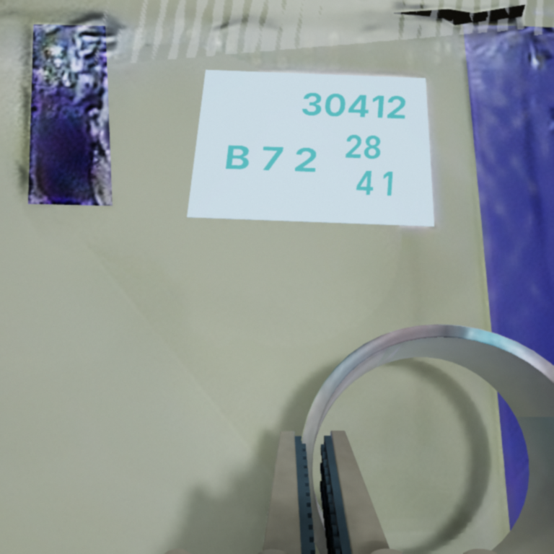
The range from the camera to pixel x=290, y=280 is 27.4 cm.
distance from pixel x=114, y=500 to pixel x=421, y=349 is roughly 14.5 cm
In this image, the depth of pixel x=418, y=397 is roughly 26.5 cm.
